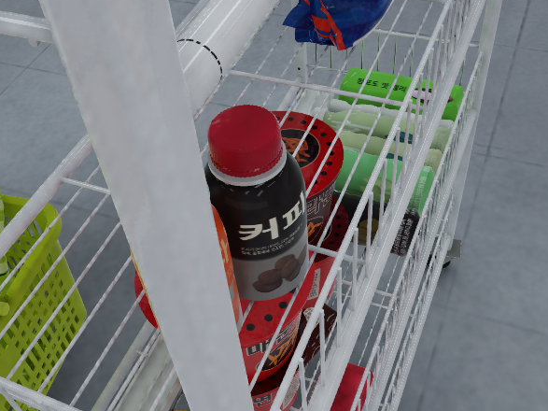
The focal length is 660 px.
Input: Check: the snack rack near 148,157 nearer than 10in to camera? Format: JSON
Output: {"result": true}
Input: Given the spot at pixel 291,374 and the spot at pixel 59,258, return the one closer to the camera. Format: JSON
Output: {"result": "spot at pixel 291,374"}
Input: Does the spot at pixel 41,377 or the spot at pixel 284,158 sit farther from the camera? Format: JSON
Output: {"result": "spot at pixel 41,377"}
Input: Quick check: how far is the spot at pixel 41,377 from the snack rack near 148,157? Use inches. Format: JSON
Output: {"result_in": 26.0}
